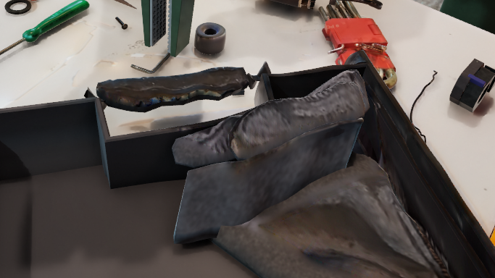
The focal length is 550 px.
From the grey cloth at (318,132), how far is the black block at (471,80), in centimetres? 16.0
Compute the real length of the grey cloth at (318,132). Measure in centimetres. 12.2
Give me the width of the grey cloth at (318,132), please. Measure in centimetres. 6.0
Nearer to camera: the black block at (471,80), or the grey cloth at (318,132)? grey cloth
